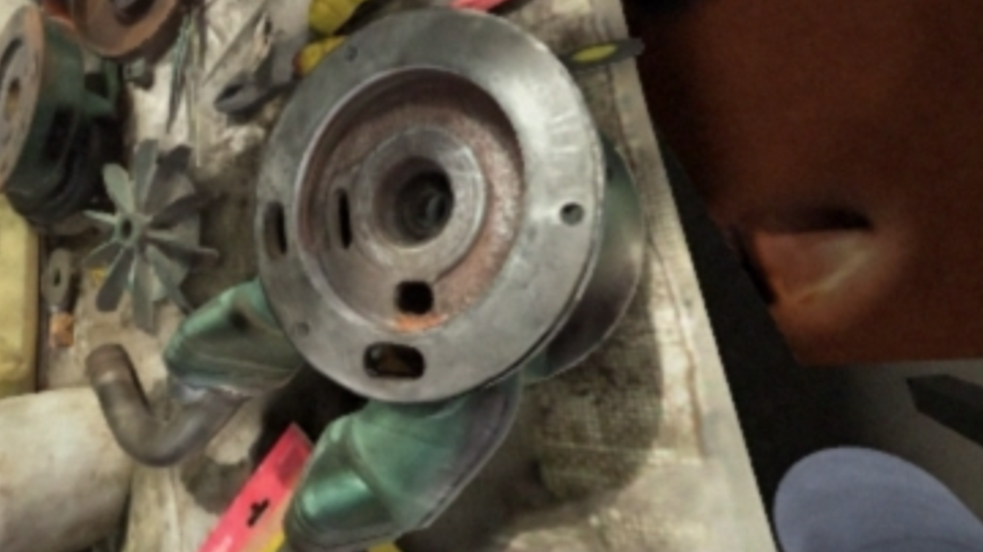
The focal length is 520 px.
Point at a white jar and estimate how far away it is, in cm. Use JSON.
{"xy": [28, 490], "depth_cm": 26.0}
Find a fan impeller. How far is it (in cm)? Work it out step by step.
Pixel: (167, 228)
Edge pixels: (111, 311), (192, 148)
Size in pixels = sqrt((192 - 111)**2 + (311 - 148)**2) = 182 px
Real size ~ 11.3 cm
Depth = focal length * real size / size in pixels = 520 * 11.3 / 182 = 32.3 cm
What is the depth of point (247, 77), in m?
0.291
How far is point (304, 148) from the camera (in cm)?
17.7
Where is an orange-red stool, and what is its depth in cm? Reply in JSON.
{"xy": [858, 138], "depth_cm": 40.7}
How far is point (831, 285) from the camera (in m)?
0.409
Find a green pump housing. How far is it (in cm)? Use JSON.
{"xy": [446, 293], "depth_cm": 15.6}
